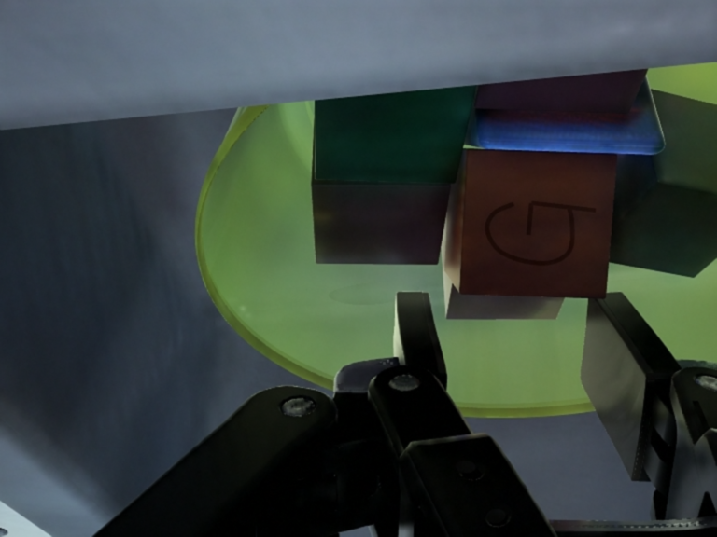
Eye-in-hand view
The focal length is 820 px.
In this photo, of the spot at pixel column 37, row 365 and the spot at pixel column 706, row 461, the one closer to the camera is the spot at pixel column 706, row 461.
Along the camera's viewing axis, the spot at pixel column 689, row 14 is 6 centimetres out.
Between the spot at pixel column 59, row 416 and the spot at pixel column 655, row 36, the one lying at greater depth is the spot at pixel column 59, row 416.
